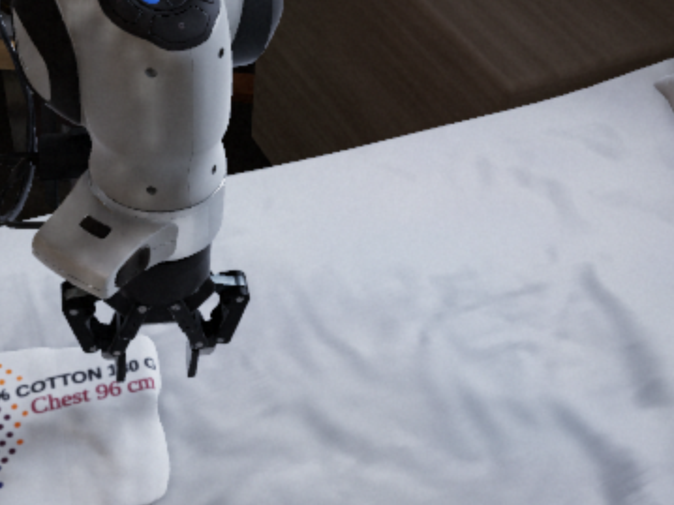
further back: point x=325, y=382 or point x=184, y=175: Point x=325, y=382
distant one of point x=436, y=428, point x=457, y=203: Point x=457, y=203
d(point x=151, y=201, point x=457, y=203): 500 millimeters
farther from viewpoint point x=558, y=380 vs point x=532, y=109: Point x=532, y=109
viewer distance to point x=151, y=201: 619 millimeters
